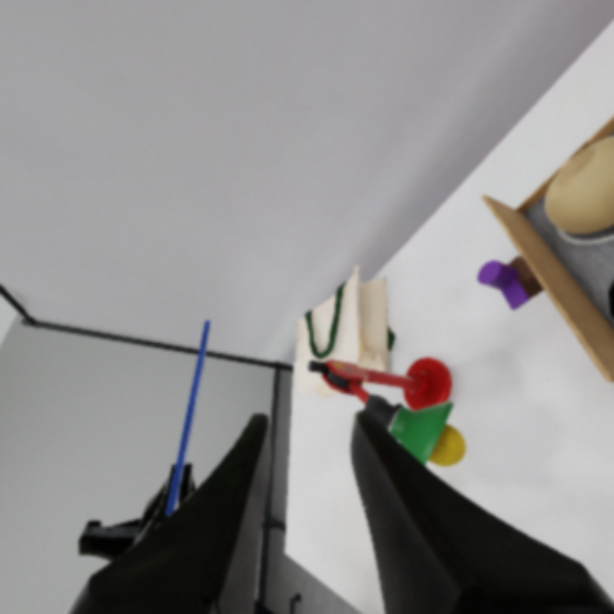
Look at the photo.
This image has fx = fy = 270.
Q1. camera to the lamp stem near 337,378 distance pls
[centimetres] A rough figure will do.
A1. 32 centimeters

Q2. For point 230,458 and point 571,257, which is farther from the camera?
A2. point 571,257

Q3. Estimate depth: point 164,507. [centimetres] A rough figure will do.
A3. 18 centimeters

